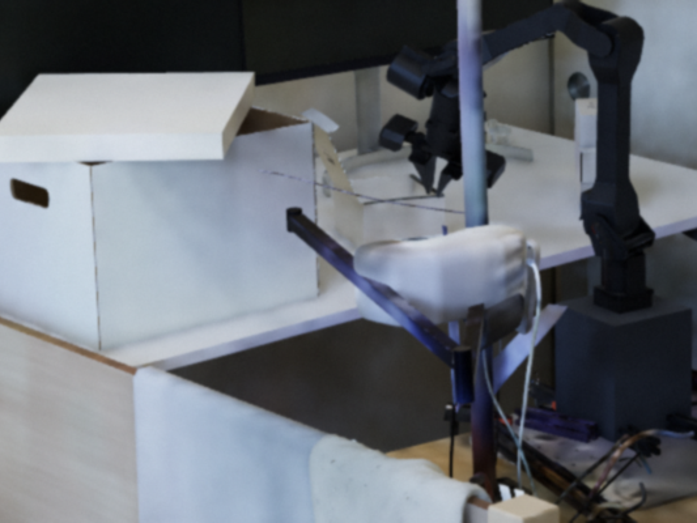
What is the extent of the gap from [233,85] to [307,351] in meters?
1.008

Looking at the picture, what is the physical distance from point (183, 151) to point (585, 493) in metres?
0.717

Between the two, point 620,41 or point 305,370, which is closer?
point 620,41

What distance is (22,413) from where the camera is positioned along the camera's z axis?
4.021 m

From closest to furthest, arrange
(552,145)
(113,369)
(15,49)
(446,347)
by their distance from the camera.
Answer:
1. (446,347)
2. (113,369)
3. (15,49)
4. (552,145)

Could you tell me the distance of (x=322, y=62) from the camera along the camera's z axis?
4.856 m

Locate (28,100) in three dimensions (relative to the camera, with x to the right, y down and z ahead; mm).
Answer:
(-464, -234, 4245)

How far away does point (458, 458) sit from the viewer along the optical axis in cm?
418.7

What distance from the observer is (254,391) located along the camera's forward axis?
5.153 metres

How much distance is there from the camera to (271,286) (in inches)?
166.91

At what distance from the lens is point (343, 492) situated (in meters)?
3.454

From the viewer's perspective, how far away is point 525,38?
13.738 ft

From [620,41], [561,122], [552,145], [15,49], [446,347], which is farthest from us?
[561,122]

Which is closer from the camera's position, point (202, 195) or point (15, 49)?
point (202, 195)

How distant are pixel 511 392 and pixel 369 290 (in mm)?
1864

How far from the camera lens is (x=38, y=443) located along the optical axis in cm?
400.5

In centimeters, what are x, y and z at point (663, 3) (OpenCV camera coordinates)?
(55.8, -45.7, 520.4)

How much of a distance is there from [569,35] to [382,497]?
3.214ft

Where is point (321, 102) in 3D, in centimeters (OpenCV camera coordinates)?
(-4.8, -27.7, 511.9)

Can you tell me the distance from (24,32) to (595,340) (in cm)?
98.3

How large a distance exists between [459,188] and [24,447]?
1.114 m

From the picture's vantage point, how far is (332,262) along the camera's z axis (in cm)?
383.3

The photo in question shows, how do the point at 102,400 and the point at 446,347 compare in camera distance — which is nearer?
the point at 446,347
